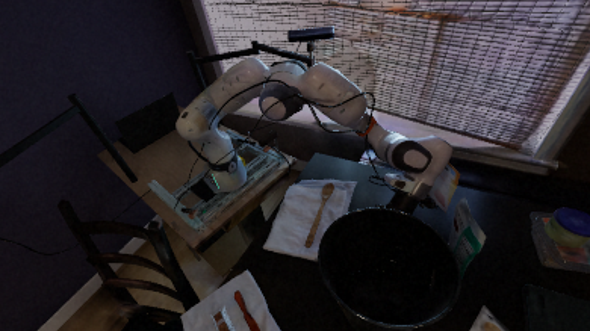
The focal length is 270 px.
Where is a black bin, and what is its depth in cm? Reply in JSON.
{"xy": [353, 260], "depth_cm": 76.6}
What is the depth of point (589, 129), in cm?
115.8
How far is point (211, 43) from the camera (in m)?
1.890
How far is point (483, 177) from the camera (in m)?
1.409
